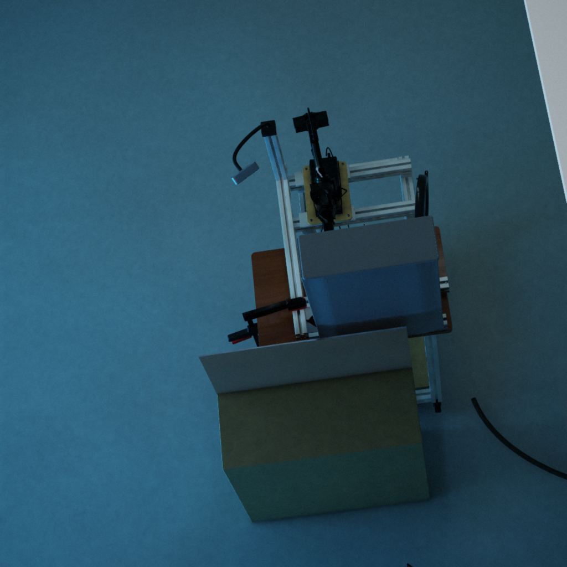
the large rectangular box located at x=298, y=432 depth estimate: 4.33 m
3D dist the spot at pixel x=293, y=308 to the large rectangular box located at x=298, y=432: 0.39 m
the spot at pixel x=282, y=432 → the grey washing machine located at x=371, y=271 length: 0.74 m
the grey washing machine located at x=371, y=271 camera range: 3.85 m
the spot at pixel x=282, y=432 depth estimate: 4.34 m
the spot at pixel x=407, y=254 camera range: 3.84 m
the spot at pixel x=293, y=308 distance from lens: 4.30 m
the spot at pixel x=424, y=340 range from camera: 4.37 m
